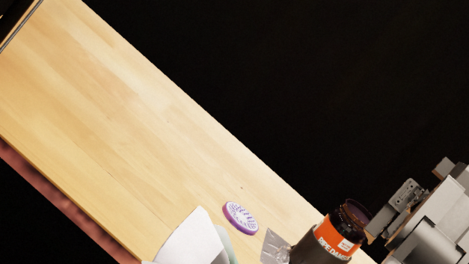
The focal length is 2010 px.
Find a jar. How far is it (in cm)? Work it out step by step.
Pixel: (336, 238)
Endpoints: (329, 212), (361, 244)
Size in the image = sqrt((361 - 329)^2 + (244 - 212)^2) = 45 px
Real size ≈ 7.0 cm
Depth = focal length * real size / size in the image = 2010 * 7.0 / 45 = 312.7 cm
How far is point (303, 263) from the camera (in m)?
3.091
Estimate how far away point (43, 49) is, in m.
3.105
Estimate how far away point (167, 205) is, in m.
2.986
